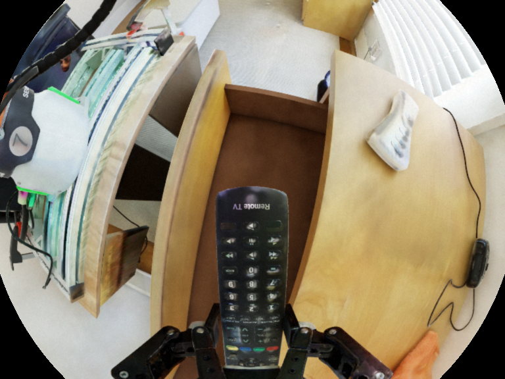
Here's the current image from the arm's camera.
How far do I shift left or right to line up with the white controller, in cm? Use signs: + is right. 15.7
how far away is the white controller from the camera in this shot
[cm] 16.4
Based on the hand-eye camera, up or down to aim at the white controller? up
